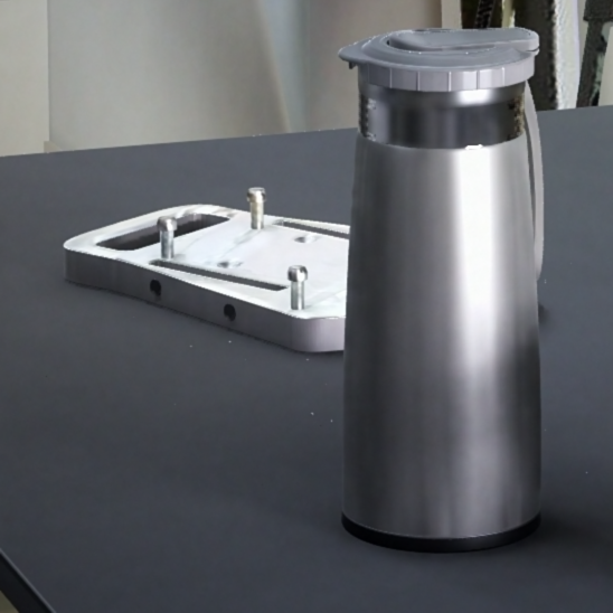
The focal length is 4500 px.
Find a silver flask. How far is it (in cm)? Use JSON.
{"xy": [416, 395], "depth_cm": 210.8}
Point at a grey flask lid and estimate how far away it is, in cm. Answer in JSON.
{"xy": [397, 56], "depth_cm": 208.7}
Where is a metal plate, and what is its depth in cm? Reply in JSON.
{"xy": [246, 292], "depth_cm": 249.1}
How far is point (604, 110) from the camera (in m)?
3.01
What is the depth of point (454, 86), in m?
2.08
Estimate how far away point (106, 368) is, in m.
2.42
